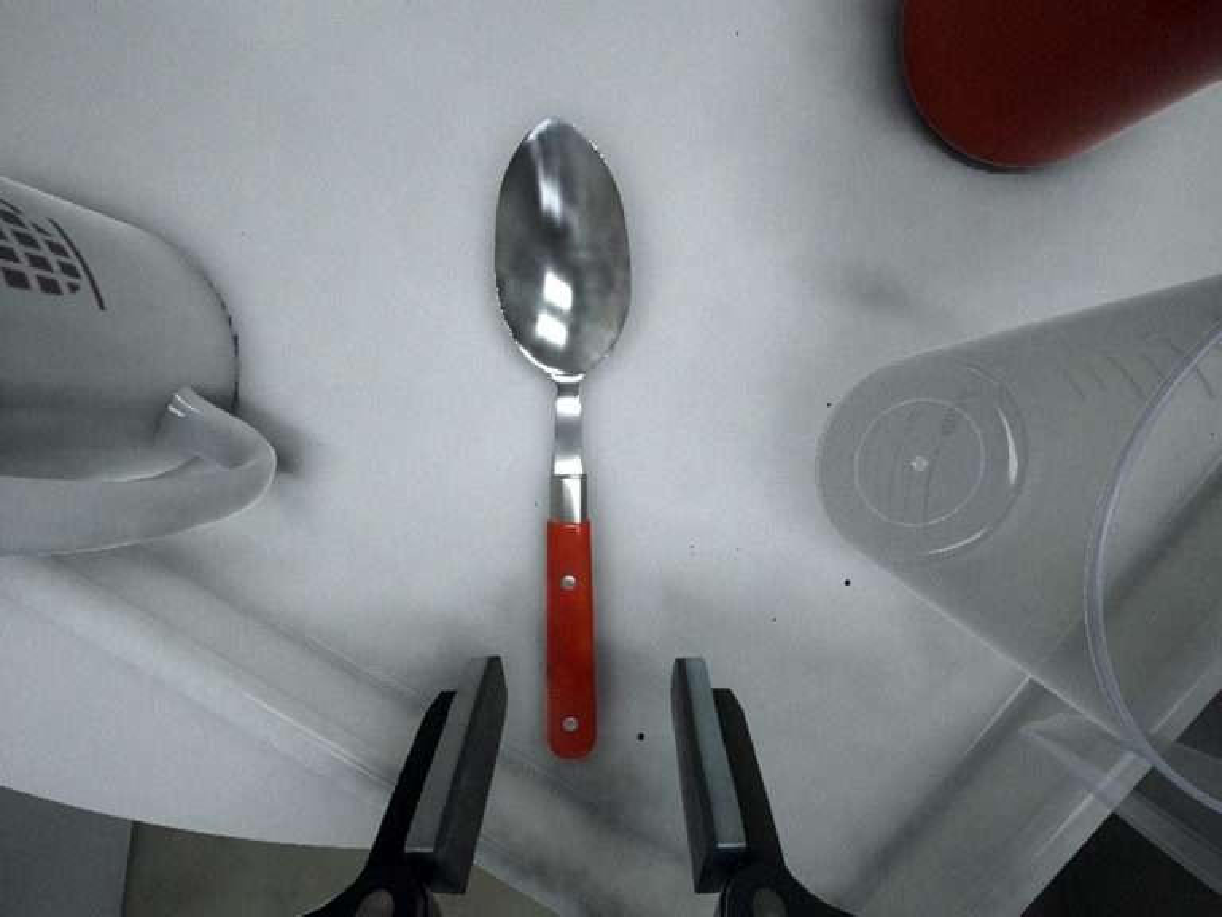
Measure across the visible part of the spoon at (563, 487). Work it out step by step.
Actual span ≈ 19.0 cm
Edge pixels: (563, 119), (563, 759)
Span in pixels = 759 − 119 = 640 px
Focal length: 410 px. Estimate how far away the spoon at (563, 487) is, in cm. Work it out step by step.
Distance from the camera = focal length × actual span ÷ span in pixels = 410 × 19.0 ÷ 640 = 12.2 cm
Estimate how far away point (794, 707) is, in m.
0.148
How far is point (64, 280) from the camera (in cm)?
9.1
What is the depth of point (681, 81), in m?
0.123
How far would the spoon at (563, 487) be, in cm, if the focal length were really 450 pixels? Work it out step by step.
Distance from the camera = focal length × actual span ÷ span in pixels = 450 × 19.0 ÷ 640 = 13.4 cm
